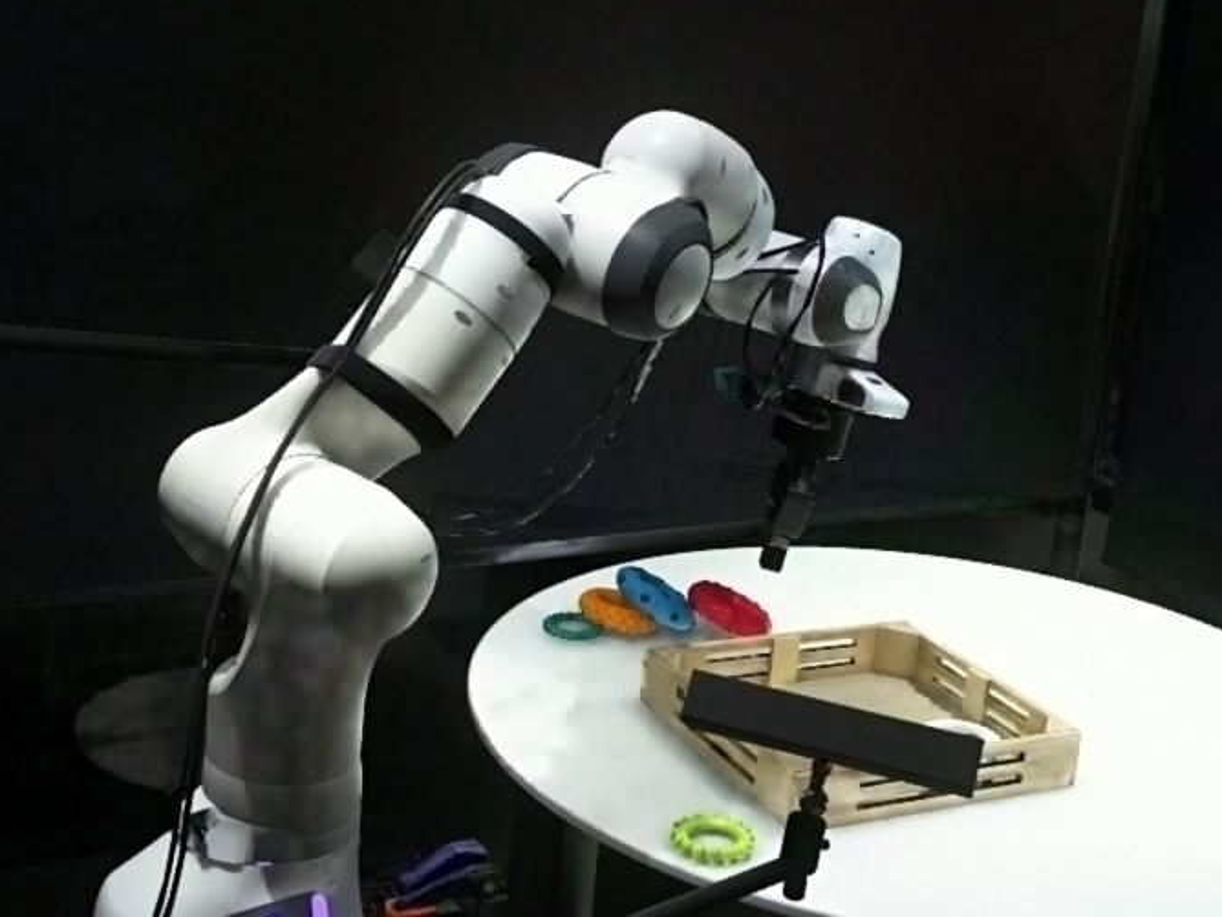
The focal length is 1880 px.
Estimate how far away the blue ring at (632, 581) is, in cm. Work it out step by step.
Real size ≈ 9.6 cm
Edge pixels: (618, 571), (693, 624)
Apparent size = √((693 - 618)² + (624 - 571)²) = 92 px
Distance = focal length × real size / apparent size = 1880 × 9.6 / 92 = 196.2 cm
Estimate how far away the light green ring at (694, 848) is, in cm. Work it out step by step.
Real size ≈ 6.8 cm
Edge pixels: (671, 832), (755, 844)
Apparent size = √((755 - 671)² + (844 - 832)²) = 85 px
Distance = focal length × real size / apparent size = 1880 × 6.8 / 85 = 150.4 cm
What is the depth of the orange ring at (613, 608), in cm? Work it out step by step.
Real size ≈ 7.3 cm
Edge pixels: (587, 591), (641, 633)
Apparent size = √((641 - 587)² + (633 - 591)²) = 68 px
Distance = focal length × real size / apparent size = 1880 × 7.3 / 68 = 201.8 cm
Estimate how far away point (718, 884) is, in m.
1.094
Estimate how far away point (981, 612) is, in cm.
212.2
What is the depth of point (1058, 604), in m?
2.169
